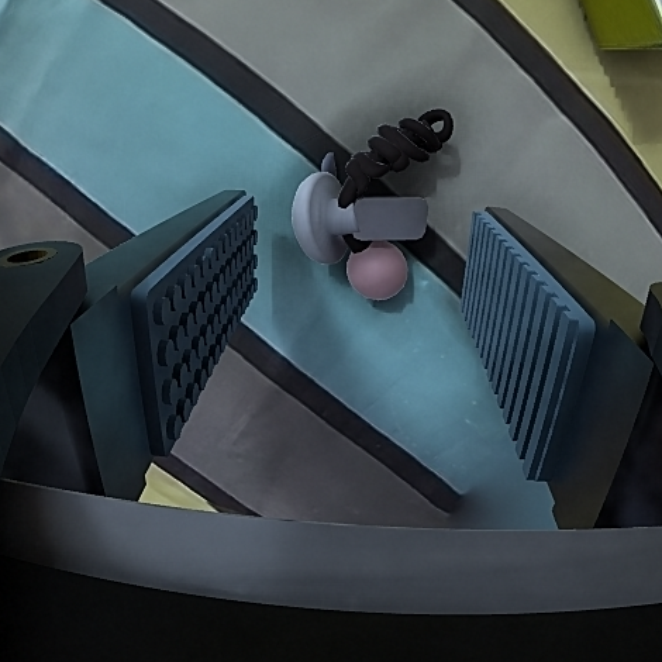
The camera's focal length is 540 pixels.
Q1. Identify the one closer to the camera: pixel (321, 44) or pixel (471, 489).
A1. pixel (321, 44)

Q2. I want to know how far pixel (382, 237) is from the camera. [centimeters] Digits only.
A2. 12.1

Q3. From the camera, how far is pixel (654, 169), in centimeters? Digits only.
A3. 12.2

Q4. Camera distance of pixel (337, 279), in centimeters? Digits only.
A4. 14.0

